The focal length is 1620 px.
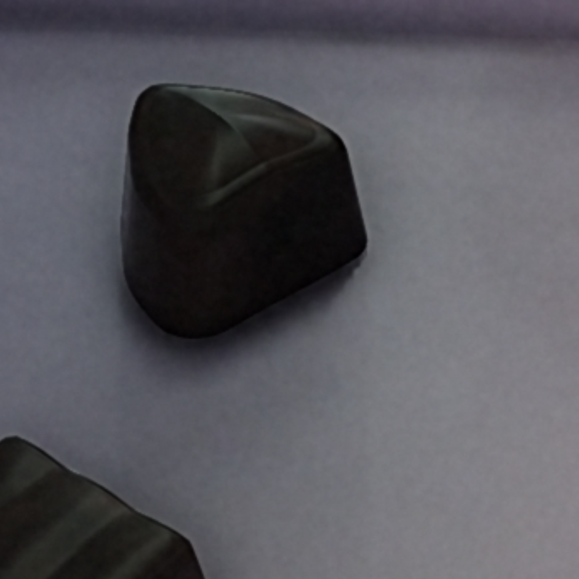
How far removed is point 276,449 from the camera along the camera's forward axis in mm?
173

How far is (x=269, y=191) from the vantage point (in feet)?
0.596

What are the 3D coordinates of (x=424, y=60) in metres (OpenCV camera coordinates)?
(0.019, -0.032, 0.230)

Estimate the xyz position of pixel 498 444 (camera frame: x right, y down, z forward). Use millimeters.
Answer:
(22, 16, 173)

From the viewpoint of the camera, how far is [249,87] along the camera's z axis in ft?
0.739

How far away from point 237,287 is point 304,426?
0.062 ft

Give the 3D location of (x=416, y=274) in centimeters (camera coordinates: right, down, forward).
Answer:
(1.5, -0.2, 19.4)

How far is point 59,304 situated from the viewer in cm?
19.1

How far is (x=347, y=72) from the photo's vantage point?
22.8cm

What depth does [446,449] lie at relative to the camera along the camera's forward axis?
17.2 cm

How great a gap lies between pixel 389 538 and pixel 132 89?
0.087 metres

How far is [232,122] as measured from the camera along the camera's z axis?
186 millimetres

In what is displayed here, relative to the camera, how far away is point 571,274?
7.64 inches

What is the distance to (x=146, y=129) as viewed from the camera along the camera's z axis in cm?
18.9
